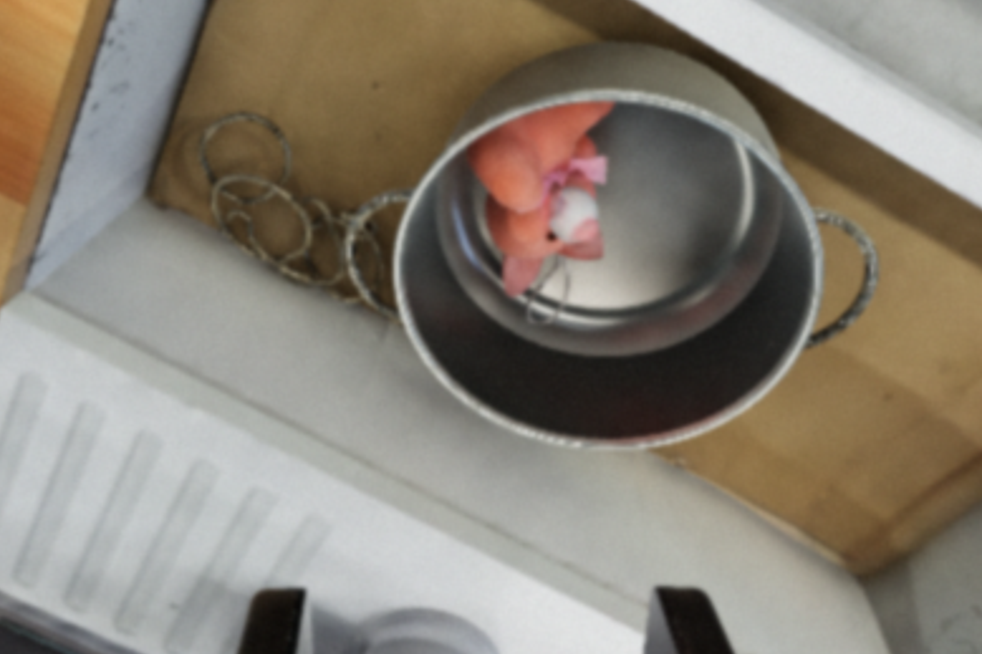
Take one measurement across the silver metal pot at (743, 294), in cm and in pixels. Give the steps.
True size ≈ 12.1 cm
Edges: (457, 398), (762, 122)
Size in the image = √((762 − 457)² + (398 − 122)²) = 411 px
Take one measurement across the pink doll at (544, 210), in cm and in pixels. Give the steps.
True size ≈ 3.5 cm
Edges: (485, 206), (598, 215)
Size in the image = √((598 − 485)² + (215 − 206)²) = 113 px
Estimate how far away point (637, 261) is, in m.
0.303
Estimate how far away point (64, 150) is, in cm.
22.4
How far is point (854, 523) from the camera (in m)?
0.343
